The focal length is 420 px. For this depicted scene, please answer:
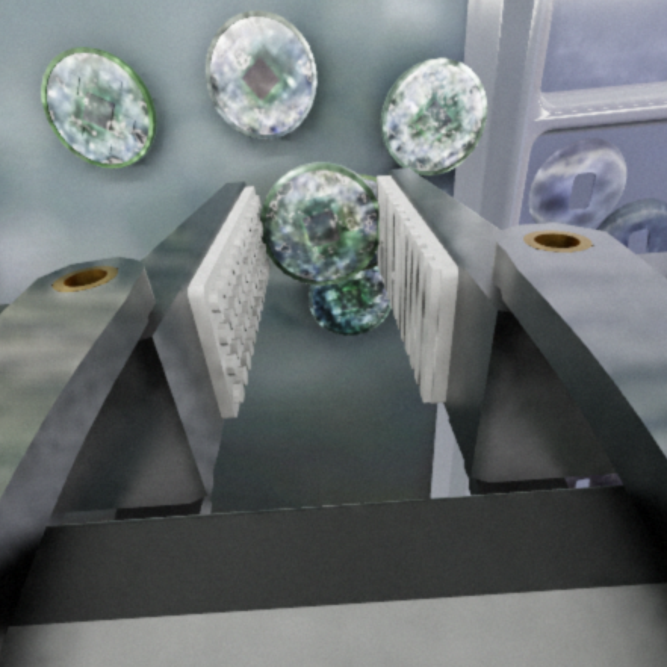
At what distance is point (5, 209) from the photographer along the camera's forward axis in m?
0.128

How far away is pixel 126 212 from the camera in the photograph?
0.427 feet

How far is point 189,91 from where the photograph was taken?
0.374 ft

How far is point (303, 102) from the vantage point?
0.112 meters

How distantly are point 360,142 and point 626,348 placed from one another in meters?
0.112

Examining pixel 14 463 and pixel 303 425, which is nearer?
pixel 14 463

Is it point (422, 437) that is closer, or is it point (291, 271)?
point (291, 271)

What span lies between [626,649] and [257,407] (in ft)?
0.536

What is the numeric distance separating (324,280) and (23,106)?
9.6 centimetres

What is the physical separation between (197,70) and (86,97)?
0.029 metres

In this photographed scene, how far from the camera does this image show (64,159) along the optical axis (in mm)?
121

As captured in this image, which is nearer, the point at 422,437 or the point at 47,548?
the point at 47,548

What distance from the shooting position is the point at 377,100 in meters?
0.117

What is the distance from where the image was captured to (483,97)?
113 millimetres

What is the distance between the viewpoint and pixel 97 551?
22mm

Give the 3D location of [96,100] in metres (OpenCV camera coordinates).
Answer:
(-0.062, -0.061, 0.109)

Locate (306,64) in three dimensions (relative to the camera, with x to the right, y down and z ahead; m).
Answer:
(-0.007, -0.069, 0.108)
